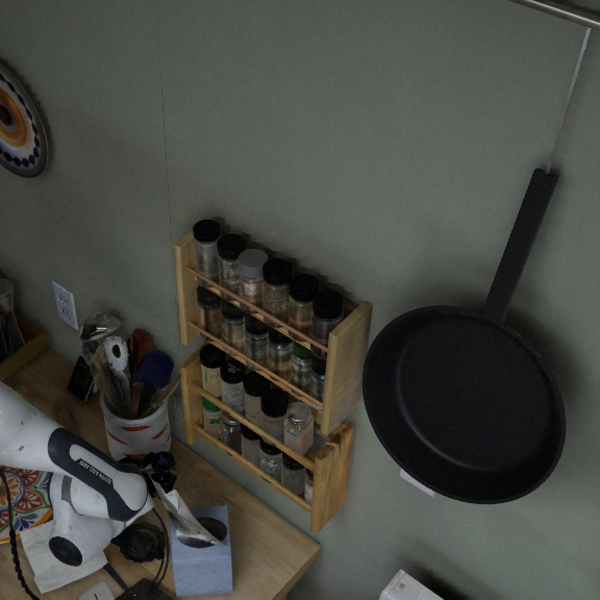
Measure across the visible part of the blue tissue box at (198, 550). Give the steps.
Real size ≈ 11.1 cm
Opposite edges: (171, 553), (231, 548)
Size in pixels = sqrt((231 - 171)^2 + (553 - 548)^2) = 60 px
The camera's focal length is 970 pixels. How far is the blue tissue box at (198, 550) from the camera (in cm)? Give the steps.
Distance = focal length * real size / size in pixels = 970 * 11.1 / 60 = 179.4 cm
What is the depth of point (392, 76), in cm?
117.7
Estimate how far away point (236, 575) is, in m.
1.908
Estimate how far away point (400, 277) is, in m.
1.363
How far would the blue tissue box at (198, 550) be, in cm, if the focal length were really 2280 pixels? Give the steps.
Distance = focal length * real size / size in pixels = 2280 * 11.1 / 60 = 421.8 cm
